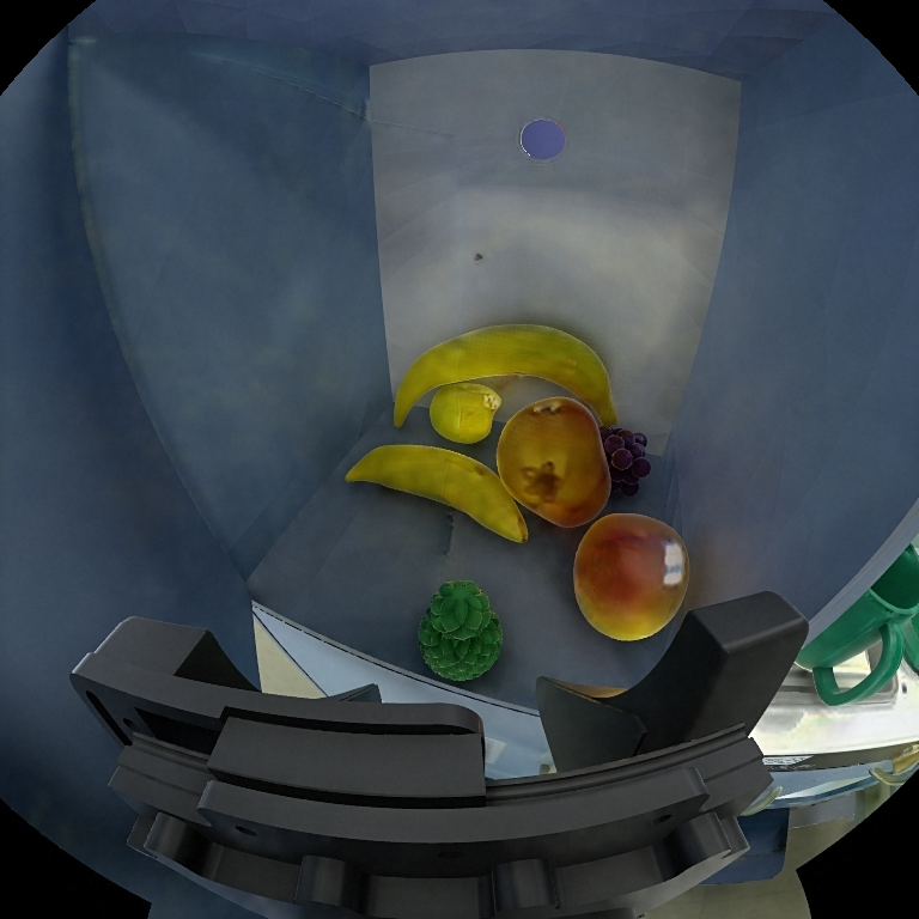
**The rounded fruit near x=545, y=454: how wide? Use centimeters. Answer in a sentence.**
I'd estimate 6.7cm.

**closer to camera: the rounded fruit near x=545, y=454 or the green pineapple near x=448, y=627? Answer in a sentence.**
The green pineapple is nearer the lens.

